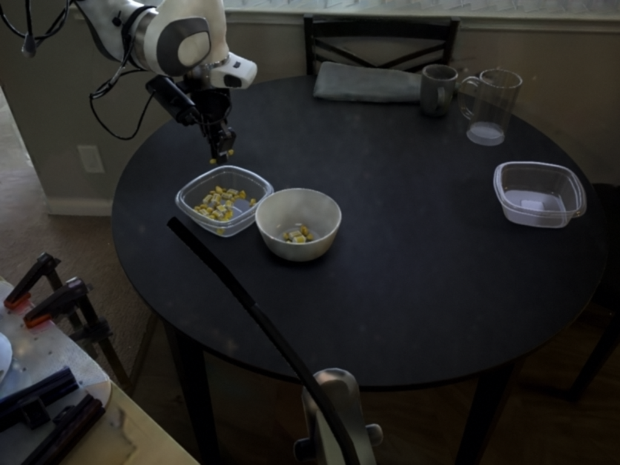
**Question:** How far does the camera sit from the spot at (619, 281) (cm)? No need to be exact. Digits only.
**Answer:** 136

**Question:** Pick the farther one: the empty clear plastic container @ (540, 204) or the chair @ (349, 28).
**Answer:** chair

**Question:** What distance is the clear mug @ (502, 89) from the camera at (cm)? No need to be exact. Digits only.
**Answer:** 120

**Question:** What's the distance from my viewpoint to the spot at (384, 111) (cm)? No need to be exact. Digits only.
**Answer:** 143

